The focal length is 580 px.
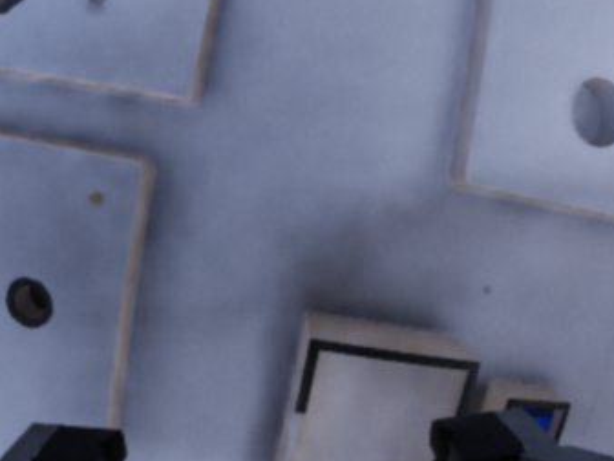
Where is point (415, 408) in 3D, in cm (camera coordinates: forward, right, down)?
(14.2, 2.8, 4.5)

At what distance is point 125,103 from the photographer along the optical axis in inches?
5.29

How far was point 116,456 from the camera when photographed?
0.265 feet

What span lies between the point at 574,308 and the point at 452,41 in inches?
3.08

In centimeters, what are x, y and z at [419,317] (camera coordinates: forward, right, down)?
(14.4, 2.8, 2.2)

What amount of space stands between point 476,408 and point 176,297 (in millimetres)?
84

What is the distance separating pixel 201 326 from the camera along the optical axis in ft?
0.466

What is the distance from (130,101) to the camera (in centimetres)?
13.4

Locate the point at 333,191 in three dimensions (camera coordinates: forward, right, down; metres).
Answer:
(0.139, 0.006, -0.009)

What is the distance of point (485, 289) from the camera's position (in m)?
0.144

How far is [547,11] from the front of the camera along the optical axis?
12.3cm

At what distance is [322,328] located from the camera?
133 millimetres

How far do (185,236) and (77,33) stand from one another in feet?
0.181

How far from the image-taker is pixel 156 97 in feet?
0.440

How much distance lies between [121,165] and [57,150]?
0.016m

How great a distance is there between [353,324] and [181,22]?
0.082 metres

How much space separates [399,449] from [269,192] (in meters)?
0.074

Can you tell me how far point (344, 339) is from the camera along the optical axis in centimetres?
12.7
